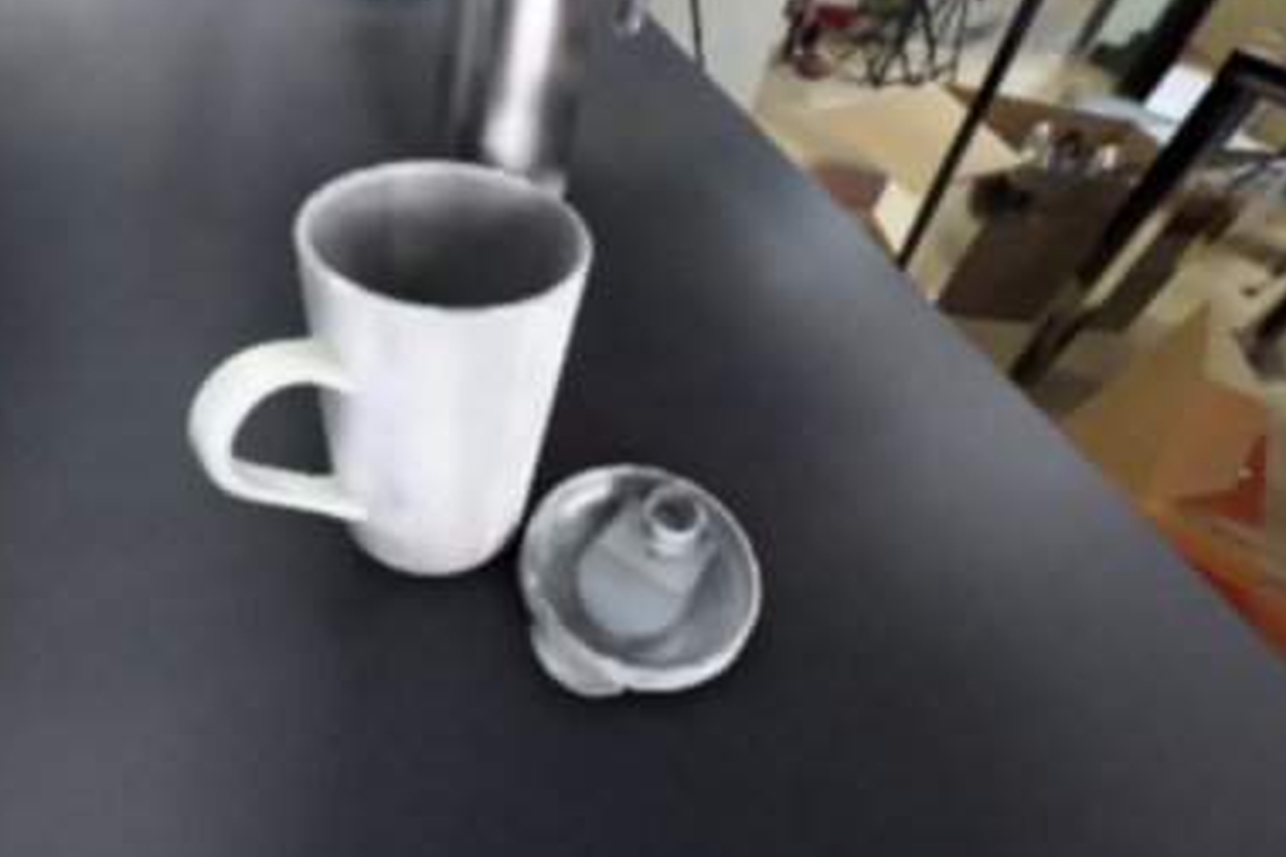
**Can I get the width of the plastic lid @ (658, 562)? Report lengths in centimeters.**
8.8cm.

